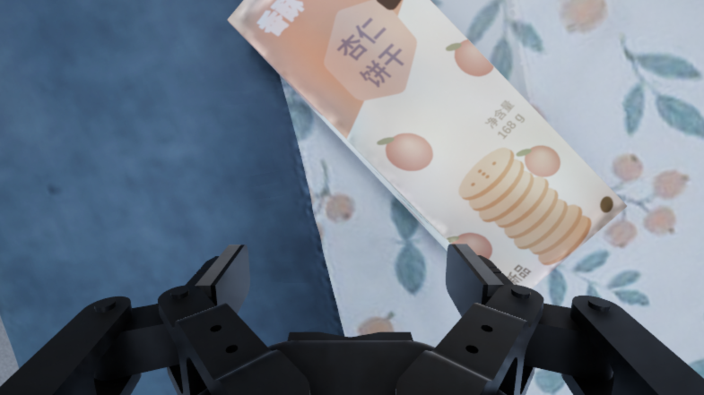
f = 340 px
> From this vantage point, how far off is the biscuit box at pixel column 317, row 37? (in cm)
I'd estimate 18.8 cm.
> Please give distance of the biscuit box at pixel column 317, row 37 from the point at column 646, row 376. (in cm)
Just about 18.8 cm.
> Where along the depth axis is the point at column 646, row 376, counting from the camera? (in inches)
About 2.9 in from the camera.
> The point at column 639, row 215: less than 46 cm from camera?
yes
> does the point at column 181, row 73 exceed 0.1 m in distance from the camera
yes
